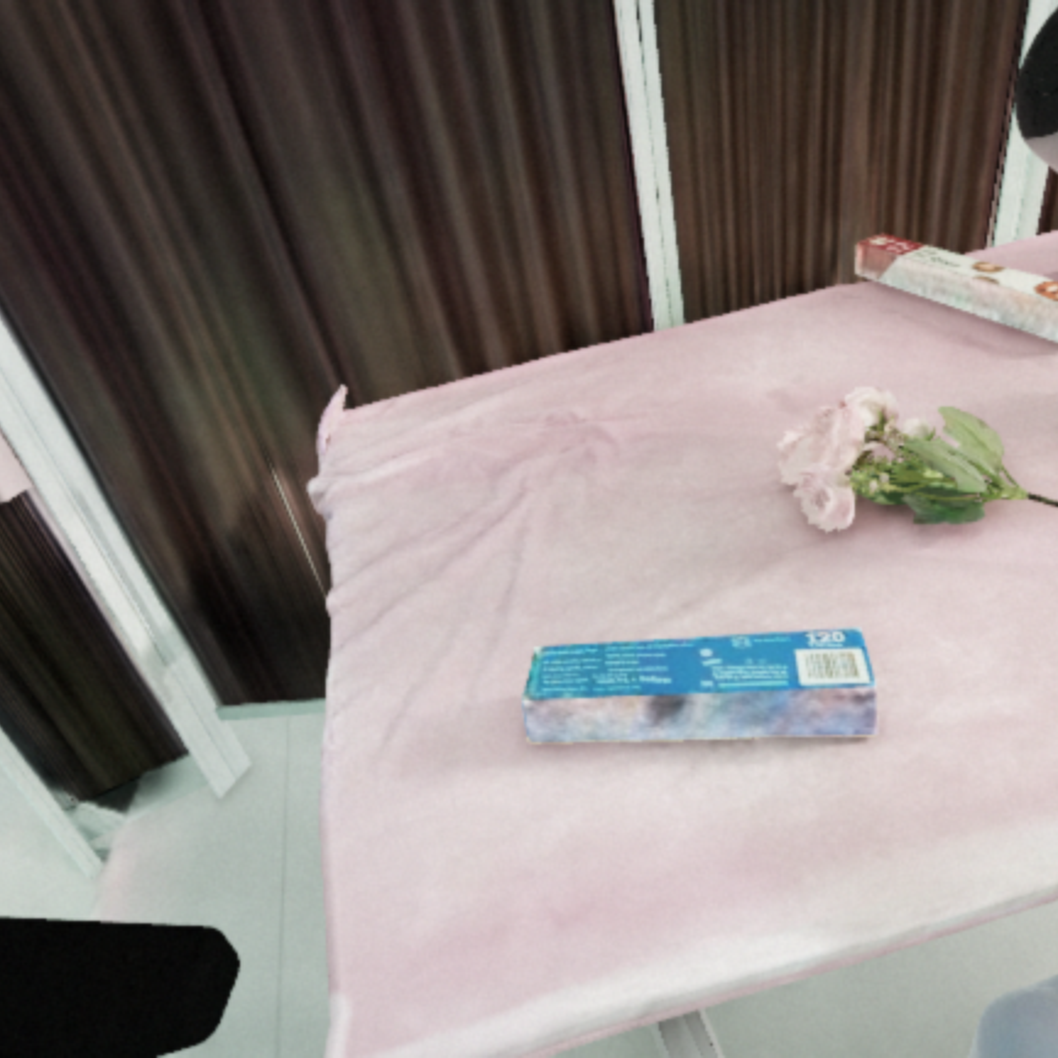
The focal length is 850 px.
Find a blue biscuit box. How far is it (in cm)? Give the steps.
Location: (652, 689)
Edge pixels: (524, 688), (876, 681)
Apparent size = √((876 - 524)² + (688 - 681)²) = 352 px
Real size ≈ 21.1 cm
Distance from the camera = focal length · real size / apparent size = 850 · 21.1 / 352 = 51.0 cm
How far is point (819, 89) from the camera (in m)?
0.997
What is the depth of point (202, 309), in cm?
104.6
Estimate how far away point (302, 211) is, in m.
0.977
